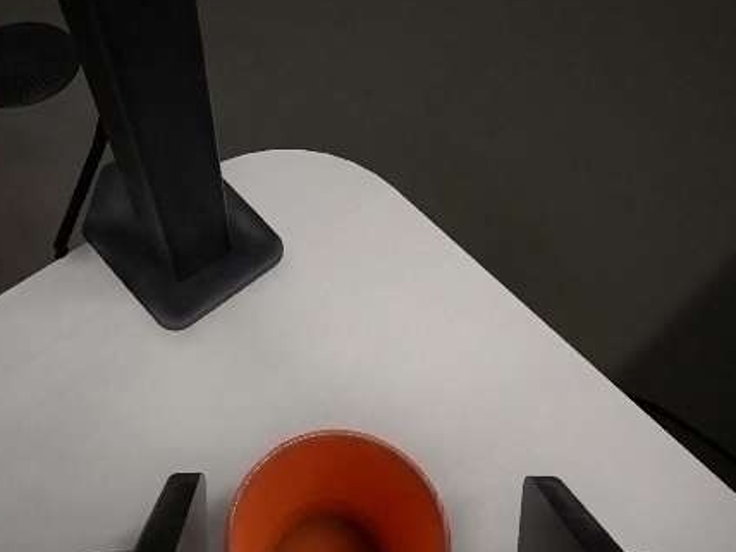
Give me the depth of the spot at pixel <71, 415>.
About 0.187 metres.
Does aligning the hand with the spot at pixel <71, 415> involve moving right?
No.
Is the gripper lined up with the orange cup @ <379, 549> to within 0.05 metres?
Yes.
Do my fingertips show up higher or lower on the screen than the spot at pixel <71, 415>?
Lower.
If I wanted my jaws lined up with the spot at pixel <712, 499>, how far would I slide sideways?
0.098 metres right.
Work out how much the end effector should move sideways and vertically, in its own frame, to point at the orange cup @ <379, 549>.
0.007 metres right, 0.023 metres down.
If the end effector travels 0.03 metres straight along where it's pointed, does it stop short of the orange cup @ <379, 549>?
No.
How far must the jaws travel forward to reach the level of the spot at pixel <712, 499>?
About 0.031 metres.
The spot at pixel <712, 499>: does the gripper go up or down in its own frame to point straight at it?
Down.
